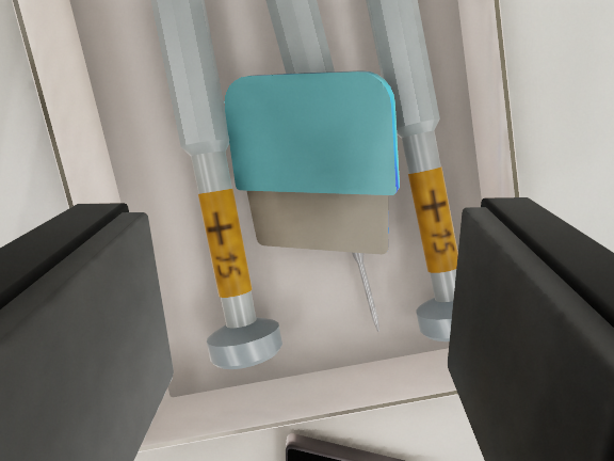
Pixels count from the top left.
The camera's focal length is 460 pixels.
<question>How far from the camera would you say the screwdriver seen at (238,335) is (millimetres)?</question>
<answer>109 mm</answer>
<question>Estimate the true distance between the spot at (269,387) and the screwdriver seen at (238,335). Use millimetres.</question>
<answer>23 mm</answer>
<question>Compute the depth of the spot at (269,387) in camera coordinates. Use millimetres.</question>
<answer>123 mm</answer>
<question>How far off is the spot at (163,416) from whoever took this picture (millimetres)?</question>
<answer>120 mm</answer>
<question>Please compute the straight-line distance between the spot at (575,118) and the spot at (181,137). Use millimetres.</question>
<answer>99 mm</answer>
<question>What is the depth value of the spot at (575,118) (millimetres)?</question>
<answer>115 mm</answer>
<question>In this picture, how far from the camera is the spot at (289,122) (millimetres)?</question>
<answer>102 mm</answer>
